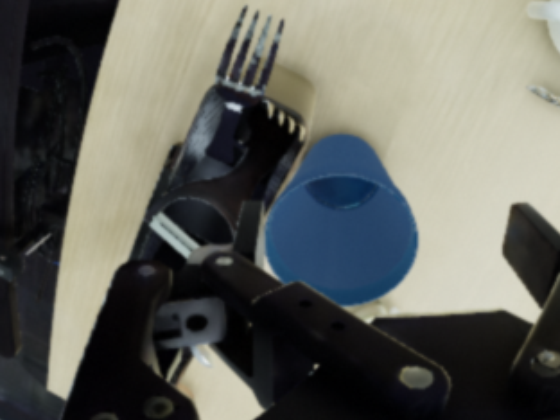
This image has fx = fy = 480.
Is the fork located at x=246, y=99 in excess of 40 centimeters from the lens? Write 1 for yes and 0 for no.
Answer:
0
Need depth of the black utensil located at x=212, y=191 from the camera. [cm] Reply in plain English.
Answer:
Estimated at 27.3 centimeters.
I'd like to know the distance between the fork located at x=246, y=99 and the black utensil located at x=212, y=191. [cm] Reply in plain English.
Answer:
approx 6.2 centimeters
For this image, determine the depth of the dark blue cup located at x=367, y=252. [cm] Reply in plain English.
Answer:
Roughly 31.5 centimeters from the viewpoint.
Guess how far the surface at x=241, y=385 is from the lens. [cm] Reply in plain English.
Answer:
The depth is 48.5 centimeters.
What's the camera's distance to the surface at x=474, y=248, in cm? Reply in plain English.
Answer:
Looks like 38.5 centimeters.
